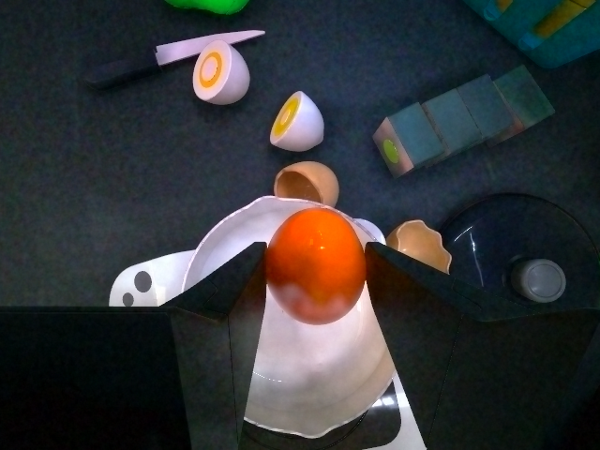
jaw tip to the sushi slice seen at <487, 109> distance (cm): 16.8
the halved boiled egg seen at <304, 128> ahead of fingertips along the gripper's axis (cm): 11.6
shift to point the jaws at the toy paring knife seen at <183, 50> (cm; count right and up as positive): -8.2, 7.7
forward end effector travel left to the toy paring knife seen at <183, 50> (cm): 17.1
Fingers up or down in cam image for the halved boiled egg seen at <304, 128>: up
